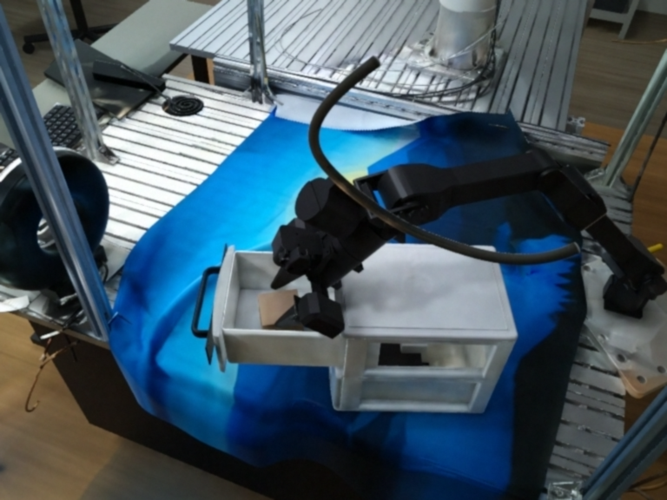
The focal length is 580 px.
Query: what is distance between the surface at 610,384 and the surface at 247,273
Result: Approximately 61.6 cm
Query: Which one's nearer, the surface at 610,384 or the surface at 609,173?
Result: The surface at 610,384
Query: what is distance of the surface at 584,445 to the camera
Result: Approximately 87.8 cm
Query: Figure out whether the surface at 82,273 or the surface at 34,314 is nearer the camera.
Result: The surface at 82,273
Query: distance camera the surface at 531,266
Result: Approximately 113.2 cm
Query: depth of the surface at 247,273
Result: Approximately 90.6 cm
